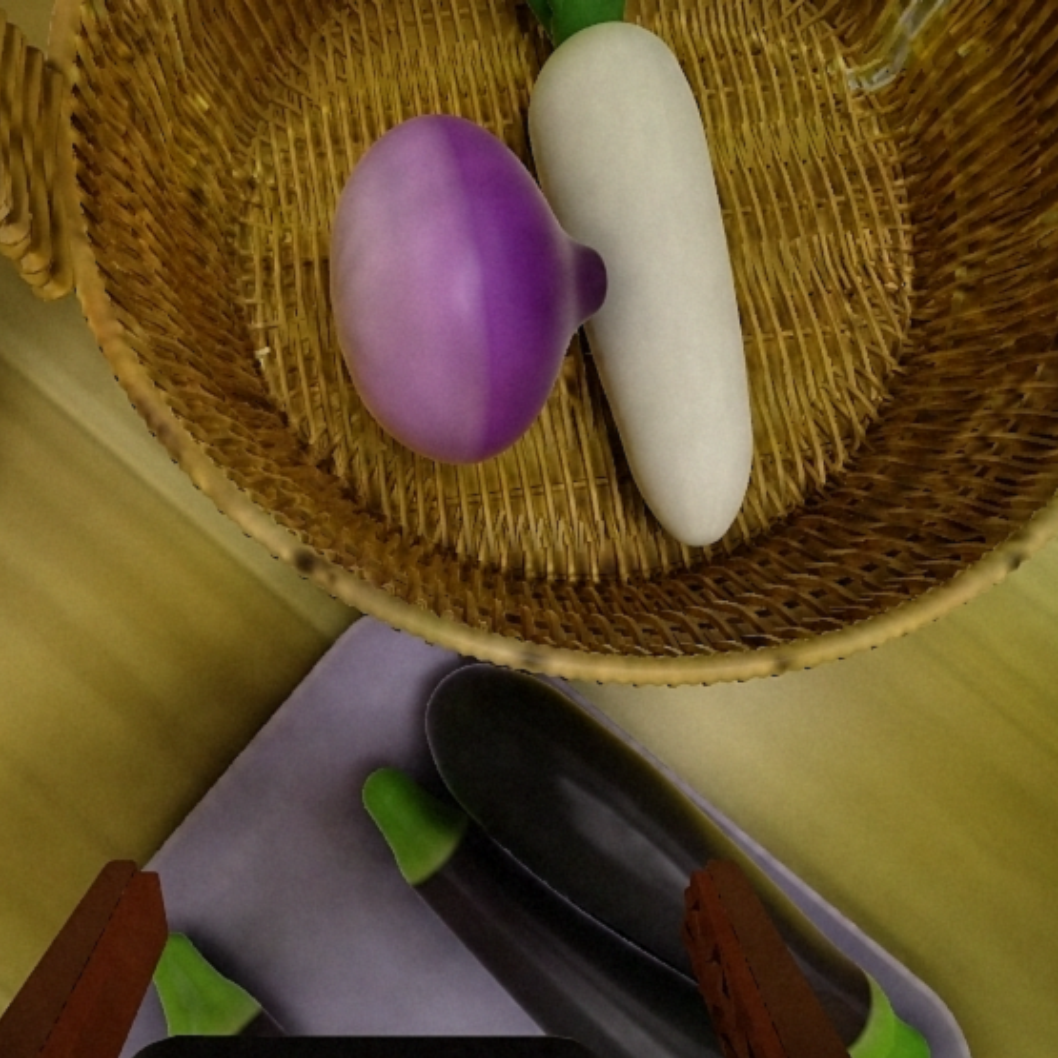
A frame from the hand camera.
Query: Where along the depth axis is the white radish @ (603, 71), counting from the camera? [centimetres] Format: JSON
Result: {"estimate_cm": 18.9}
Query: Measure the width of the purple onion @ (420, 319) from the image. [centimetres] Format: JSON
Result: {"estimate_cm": 6.2}
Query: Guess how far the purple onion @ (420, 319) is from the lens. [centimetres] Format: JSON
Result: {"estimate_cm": 15.2}
